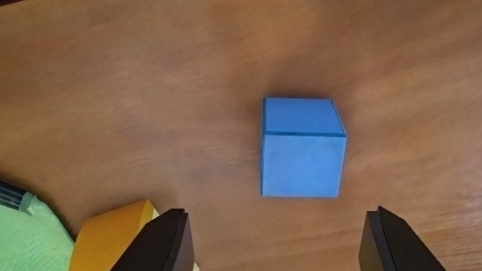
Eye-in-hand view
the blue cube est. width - 1.2 inches.
